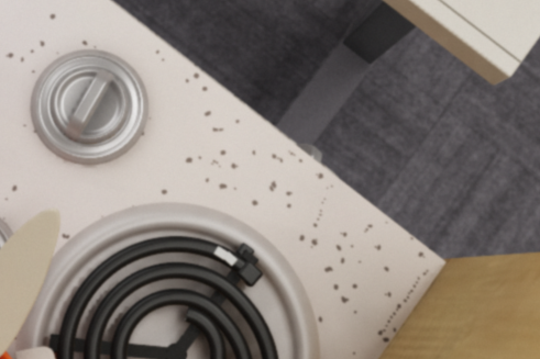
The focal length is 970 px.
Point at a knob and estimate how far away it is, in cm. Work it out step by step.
Position in the image: (75, 114)
Endpoints: (29, 107), (148, 107)
Size in pixels = 148 - 29 = 119 px
True size ≈ 5.6 cm
Distance = focal length × true size / size in pixels = 970 × 5.6 / 119 = 45.6 cm
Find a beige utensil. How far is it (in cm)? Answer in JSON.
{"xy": [10, 284], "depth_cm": 38.3}
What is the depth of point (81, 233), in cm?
44.9
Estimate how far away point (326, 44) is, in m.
1.108
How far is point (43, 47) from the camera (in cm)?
46.7
